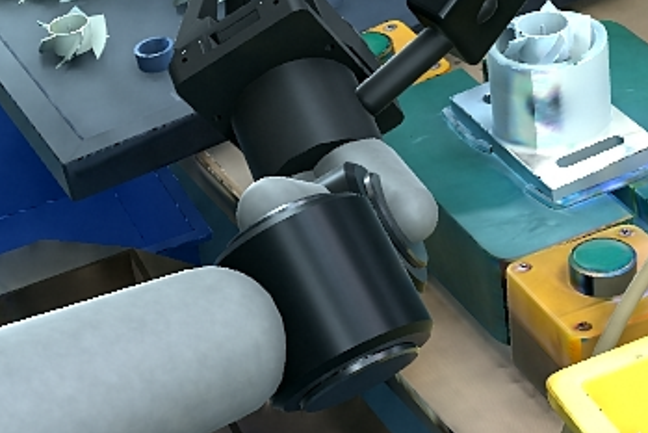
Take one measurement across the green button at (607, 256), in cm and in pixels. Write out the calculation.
Physical size ≈ 2.4 cm
Edge pixels: (573, 256), (631, 256)
Size in the image = 631 − 573 = 58 px
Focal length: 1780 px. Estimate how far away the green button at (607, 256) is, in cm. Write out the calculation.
Distance = focal length × physical size / size in the image = 1780 × 2.4 / 58 = 73.7 cm
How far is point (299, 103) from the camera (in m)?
0.725
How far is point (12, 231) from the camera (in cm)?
234.4
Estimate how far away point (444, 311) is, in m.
0.848
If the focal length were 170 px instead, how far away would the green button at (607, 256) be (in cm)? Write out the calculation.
Distance = focal length × physical size / size in the image = 170 × 2.4 / 58 = 7.0 cm
